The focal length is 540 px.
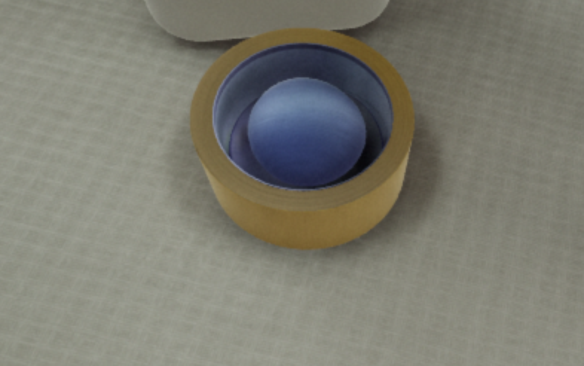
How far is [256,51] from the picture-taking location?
0.847ft

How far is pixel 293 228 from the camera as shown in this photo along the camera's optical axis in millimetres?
231

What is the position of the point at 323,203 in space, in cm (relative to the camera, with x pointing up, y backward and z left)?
(-0.8, -21.7, -1.4)

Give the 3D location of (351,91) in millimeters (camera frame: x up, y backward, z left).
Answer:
(45, -275, -31)

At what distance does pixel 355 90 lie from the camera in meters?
0.27

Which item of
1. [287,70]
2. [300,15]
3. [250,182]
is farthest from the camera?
[300,15]

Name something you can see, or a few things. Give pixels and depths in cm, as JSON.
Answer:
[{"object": "yellow tape roll", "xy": [393, 98], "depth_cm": 24.1}]

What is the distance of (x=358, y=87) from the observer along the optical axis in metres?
0.27

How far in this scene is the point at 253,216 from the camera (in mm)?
233

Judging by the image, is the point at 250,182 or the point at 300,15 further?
the point at 300,15

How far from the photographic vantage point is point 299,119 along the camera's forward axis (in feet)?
0.77

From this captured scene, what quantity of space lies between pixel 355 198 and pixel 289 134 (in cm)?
4.1

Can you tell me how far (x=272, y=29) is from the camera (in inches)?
11.93

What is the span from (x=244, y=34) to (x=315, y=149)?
0.10 metres

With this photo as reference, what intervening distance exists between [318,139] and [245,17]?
96 millimetres

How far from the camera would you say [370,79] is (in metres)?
0.25

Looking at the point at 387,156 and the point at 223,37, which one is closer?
the point at 387,156
